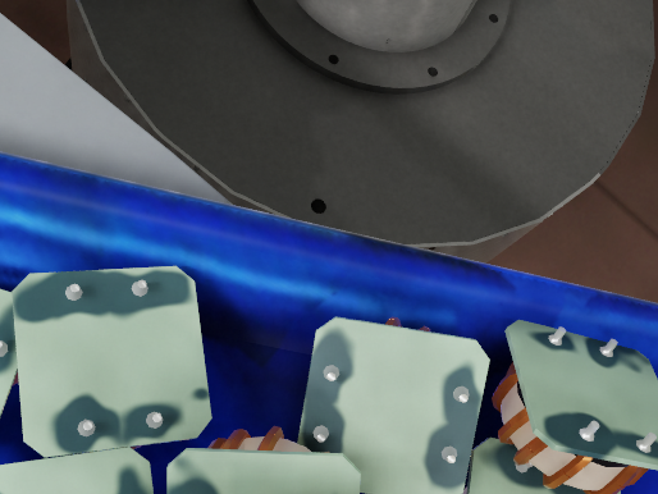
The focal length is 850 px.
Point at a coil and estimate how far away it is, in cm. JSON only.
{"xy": [352, 393], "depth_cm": 17.5}
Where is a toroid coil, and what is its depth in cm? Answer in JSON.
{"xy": [137, 365], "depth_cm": 17.0}
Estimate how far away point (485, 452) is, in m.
0.184
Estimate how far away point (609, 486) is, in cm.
17.6
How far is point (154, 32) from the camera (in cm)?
67.4
